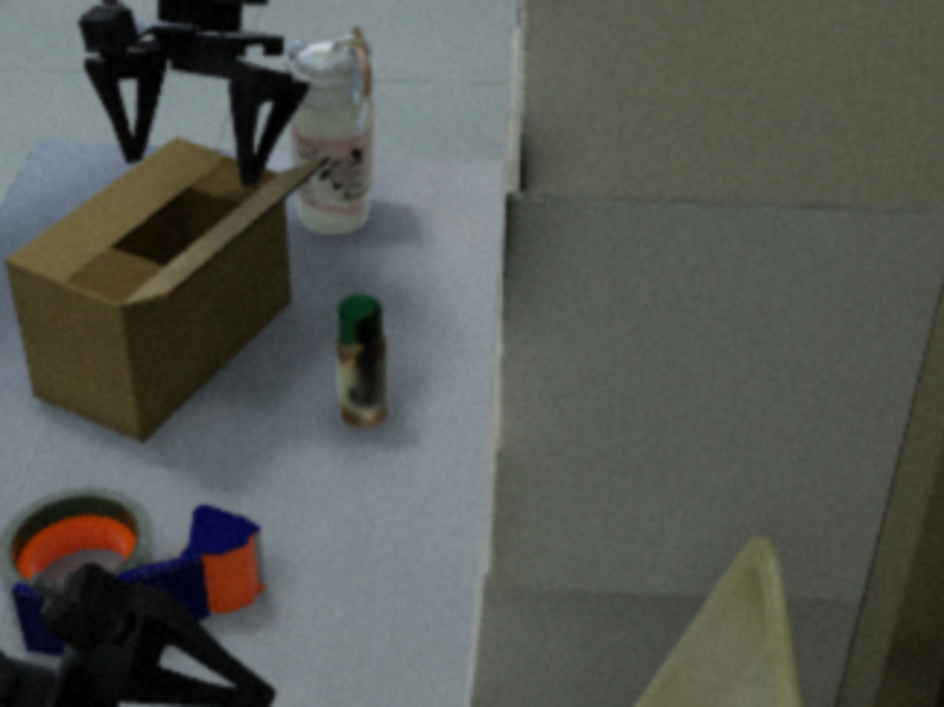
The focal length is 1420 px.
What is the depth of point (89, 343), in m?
1.004
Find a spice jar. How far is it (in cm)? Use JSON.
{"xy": [358, 387], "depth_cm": 103.0}
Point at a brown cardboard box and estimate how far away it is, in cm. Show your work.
Position in the image: (176, 296)
Edge pixels: (99, 191), (245, 344)
Apparent size = √((245 - 99)² + (344 - 191)²) = 211 px
True size ≈ 16.5 cm
Depth = focal length × true size / apparent size = 1420 × 16.5 / 211 = 111.0 cm
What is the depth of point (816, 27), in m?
0.507
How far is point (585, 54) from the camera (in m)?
0.513
